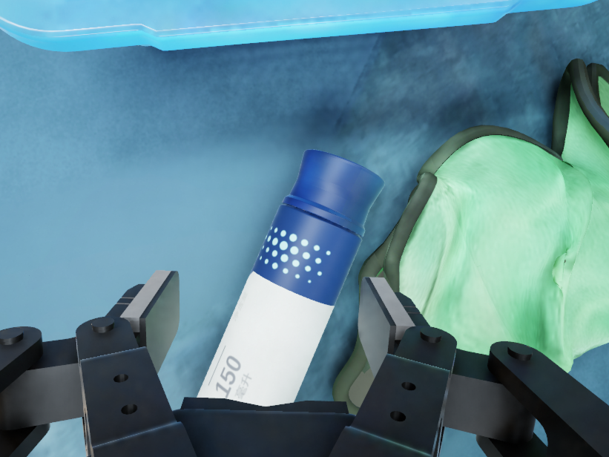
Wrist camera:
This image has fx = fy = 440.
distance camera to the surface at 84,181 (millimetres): 252
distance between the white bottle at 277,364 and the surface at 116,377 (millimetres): 147
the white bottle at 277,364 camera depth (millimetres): 218
